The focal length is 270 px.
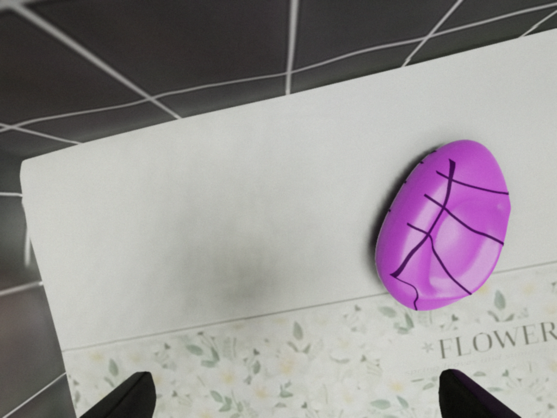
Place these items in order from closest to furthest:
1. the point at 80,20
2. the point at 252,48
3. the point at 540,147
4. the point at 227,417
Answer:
1. the point at 80,20
2. the point at 252,48
3. the point at 540,147
4. the point at 227,417

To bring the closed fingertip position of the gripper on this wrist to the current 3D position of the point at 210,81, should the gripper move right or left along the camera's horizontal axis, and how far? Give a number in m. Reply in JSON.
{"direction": "left", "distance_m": 0.061}

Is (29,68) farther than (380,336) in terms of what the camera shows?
No

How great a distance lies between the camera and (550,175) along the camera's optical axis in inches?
10.85

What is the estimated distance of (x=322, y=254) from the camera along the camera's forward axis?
29.3 centimetres

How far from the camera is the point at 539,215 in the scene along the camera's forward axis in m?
0.278

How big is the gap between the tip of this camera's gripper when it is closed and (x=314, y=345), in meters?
0.233

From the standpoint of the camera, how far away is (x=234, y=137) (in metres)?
0.291

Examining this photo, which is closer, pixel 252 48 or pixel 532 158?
pixel 252 48

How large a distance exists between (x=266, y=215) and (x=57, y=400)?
0.338 m

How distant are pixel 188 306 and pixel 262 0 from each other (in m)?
0.288

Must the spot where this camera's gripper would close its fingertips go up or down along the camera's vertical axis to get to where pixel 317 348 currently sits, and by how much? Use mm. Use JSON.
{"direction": "down", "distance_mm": 97}

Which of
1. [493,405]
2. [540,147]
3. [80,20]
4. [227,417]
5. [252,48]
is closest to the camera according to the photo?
[493,405]

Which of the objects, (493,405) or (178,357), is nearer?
(493,405)

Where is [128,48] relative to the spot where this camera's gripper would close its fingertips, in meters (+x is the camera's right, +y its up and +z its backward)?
(-0.095, 0.153, -0.073)

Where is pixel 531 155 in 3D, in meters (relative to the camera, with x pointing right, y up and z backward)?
(0.258, 0.055, -0.275)

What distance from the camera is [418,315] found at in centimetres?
29.1

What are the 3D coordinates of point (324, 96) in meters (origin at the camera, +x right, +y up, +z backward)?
(0.048, 0.118, -0.283)

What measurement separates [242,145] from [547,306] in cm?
36.3

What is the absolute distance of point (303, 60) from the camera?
0.222 metres

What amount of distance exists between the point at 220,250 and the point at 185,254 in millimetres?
39

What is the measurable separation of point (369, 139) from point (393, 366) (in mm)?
247

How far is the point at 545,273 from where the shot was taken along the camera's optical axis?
0.281m

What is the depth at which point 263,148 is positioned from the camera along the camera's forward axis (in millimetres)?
290

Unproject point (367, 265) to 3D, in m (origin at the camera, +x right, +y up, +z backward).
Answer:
(0.096, -0.061, -0.291)

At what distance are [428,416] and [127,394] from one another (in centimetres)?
35.0

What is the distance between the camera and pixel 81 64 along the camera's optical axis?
6.40 inches
